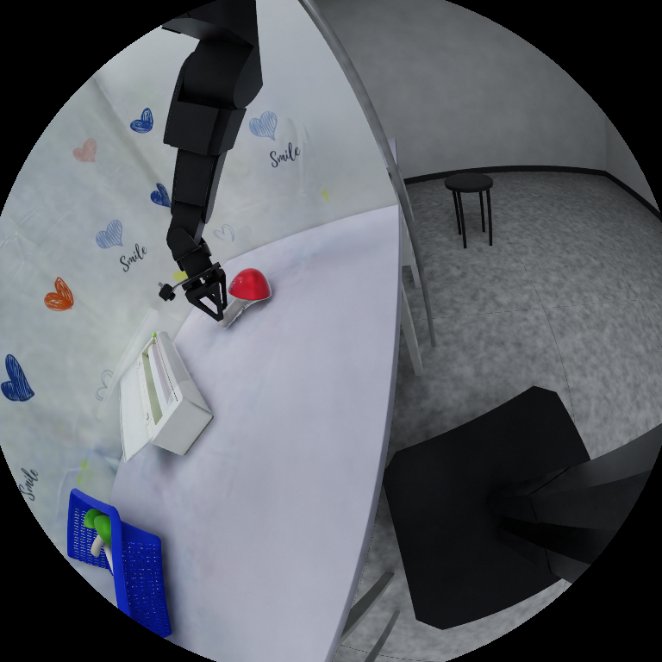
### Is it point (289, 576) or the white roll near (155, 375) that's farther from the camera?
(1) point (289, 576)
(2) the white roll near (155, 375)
(2)

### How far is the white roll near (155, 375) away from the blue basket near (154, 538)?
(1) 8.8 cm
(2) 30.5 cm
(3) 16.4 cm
(2)

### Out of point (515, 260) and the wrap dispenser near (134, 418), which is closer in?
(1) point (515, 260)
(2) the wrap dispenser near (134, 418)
(2)

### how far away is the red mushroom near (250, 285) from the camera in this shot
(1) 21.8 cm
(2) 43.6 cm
(2)

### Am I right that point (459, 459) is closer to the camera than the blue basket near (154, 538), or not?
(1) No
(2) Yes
(1)

